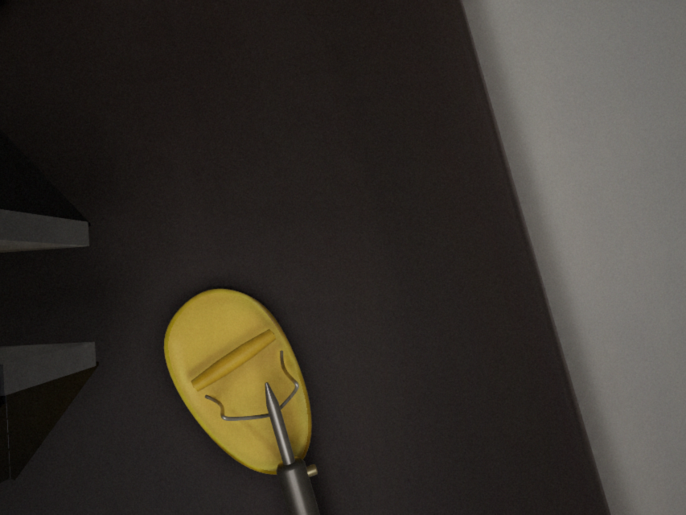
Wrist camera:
<question>Estimate the camera's range to the surface at x=303, y=159. Give it in centimeters. Format: JSON</question>
<answer>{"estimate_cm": 23.0}</answer>
<question>Estimate the camera's range to the soldering iron at x=295, y=503. Give it in centimeters. Format: JSON</question>
<answer>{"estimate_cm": 18.9}</answer>
<question>Estimate the camera's range to the surface at x=423, y=368. Give it in centimeters. Format: JSON</question>
<answer>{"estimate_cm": 23.3}</answer>
